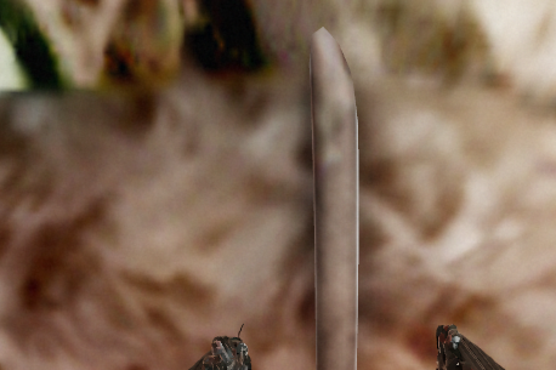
point (355,345) vs point (346,149) closer to fingers: point (355,345)
